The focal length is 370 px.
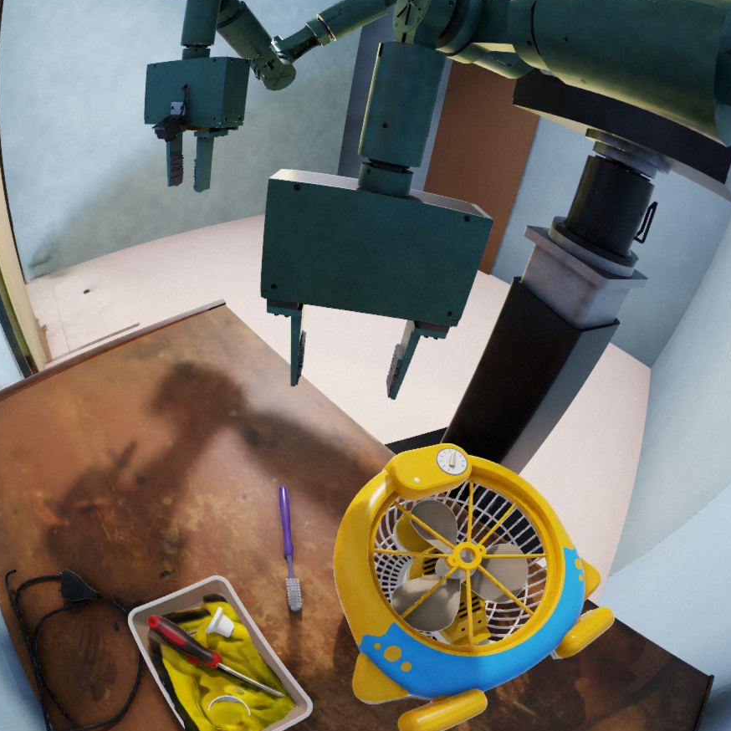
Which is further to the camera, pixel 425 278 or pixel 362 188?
pixel 425 278

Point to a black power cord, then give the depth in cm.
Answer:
[78,586], 26.5 cm

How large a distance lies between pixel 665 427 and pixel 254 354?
1.913m

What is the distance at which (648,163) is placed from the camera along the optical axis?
0.311 metres

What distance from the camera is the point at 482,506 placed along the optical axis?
2.484ft

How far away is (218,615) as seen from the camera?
0.915 feet

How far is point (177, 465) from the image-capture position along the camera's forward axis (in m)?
0.437

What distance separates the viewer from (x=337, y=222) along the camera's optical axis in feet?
0.748

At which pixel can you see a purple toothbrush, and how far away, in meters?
[292, 585], 0.344 meters

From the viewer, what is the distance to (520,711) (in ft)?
0.846

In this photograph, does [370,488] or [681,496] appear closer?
[370,488]

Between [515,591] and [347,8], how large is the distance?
34.12 inches

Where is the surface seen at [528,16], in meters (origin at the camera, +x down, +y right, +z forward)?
(-0.158, 0.075, 0.105)

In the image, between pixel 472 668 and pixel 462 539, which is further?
pixel 462 539

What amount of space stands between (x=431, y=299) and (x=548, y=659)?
0.428m

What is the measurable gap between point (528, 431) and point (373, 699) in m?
0.462

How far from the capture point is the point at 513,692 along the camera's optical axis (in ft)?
0.907

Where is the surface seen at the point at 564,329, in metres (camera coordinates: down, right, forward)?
(-0.043, 0.258, 0.437)

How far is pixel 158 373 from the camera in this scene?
0.549m
